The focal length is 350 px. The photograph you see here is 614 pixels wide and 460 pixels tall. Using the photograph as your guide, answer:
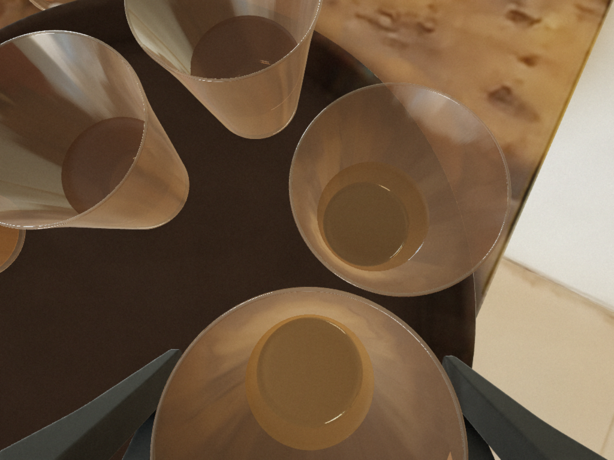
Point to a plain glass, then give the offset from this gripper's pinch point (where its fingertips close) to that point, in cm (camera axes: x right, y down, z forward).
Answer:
[407, 205], offset (5.0, -5.4, 7.5)

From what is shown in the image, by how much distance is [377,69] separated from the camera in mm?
226

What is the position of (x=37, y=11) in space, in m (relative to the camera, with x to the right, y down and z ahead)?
(-0.179, -0.146, 0.236)

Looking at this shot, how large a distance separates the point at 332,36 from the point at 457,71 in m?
0.083

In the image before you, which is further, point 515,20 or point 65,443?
point 515,20

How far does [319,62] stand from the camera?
21.0 centimetres

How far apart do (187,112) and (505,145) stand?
0.645ft

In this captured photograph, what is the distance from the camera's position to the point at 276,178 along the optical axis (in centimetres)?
21.3

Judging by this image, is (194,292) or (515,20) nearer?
(194,292)

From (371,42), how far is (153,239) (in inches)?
7.22

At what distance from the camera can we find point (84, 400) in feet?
0.639

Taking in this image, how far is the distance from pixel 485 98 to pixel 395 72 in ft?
0.192

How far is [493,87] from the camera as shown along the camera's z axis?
22.2 cm

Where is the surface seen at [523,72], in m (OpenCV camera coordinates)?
(0.136, -0.100, 0.224)

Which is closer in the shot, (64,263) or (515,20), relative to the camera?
(64,263)

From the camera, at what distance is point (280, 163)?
21.4 centimetres

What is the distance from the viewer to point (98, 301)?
8.00 inches

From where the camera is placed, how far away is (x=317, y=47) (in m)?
0.204
